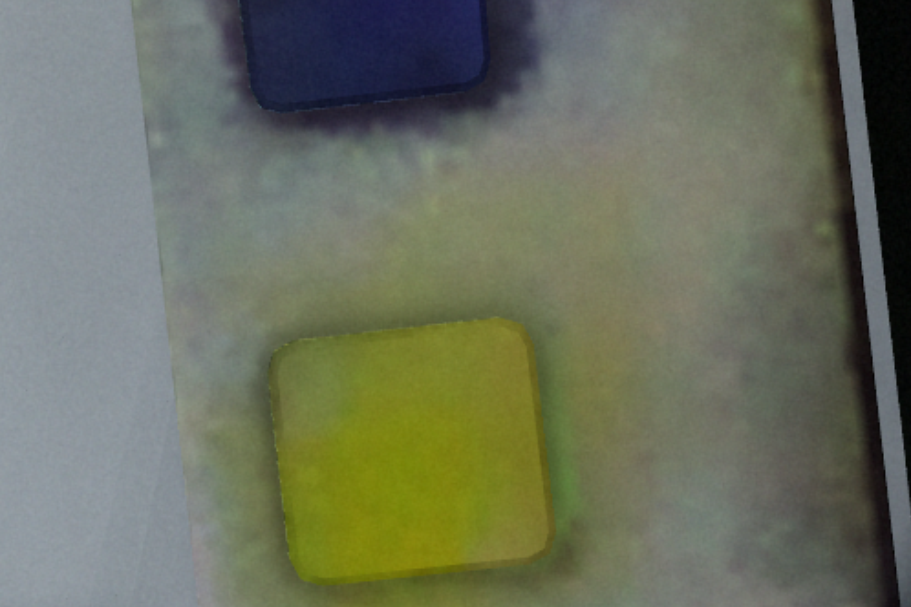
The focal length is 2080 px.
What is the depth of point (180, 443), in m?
0.216
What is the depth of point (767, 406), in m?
0.215
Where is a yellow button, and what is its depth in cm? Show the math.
Location: (364, 408)
Edges: (278, 467), (544, 437)
Apparent size = sqrt((544 - 278)^2 + (467 - 437)^2) = 268 px
True size ≈ 2.7 cm
Depth = focal length * true size / apparent size = 2080 * 2.7 / 268 = 21.0 cm
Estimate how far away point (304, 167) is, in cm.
21.6
